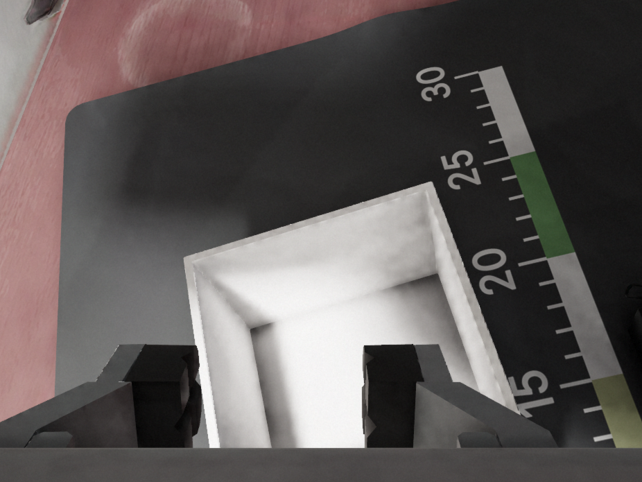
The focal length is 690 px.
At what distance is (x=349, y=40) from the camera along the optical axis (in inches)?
13.50

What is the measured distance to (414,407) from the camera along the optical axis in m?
0.118

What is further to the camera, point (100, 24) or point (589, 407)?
point (100, 24)

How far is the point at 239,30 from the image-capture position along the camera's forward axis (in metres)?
0.367

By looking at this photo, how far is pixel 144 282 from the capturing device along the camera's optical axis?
0.986 ft

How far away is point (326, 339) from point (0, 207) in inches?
7.32

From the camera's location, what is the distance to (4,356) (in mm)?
300

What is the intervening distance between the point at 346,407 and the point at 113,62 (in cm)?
23.5

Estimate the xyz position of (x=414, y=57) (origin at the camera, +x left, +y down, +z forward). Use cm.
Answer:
(-4.5, -8.7, 32.9)

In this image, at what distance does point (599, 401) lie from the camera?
0.781 ft

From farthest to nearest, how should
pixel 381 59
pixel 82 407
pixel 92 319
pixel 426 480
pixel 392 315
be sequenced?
pixel 381 59, pixel 92 319, pixel 392 315, pixel 82 407, pixel 426 480

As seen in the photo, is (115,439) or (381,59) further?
(381,59)

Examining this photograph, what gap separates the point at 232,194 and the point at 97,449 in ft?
0.769

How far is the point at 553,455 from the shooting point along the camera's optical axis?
0.082 m

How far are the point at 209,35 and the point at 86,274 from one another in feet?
0.482

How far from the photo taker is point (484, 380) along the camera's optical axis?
0.218 meters

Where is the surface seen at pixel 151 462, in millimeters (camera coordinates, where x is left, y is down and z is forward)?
(20, 26, 80)

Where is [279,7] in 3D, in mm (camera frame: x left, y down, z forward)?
(22, -125, 369)

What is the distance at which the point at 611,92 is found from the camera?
298mm

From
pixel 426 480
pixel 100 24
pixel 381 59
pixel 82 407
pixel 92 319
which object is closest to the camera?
pixel 426 480

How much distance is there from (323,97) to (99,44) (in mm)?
142

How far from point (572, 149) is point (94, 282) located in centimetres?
21.5

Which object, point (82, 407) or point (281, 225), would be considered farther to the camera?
point (281, 225)
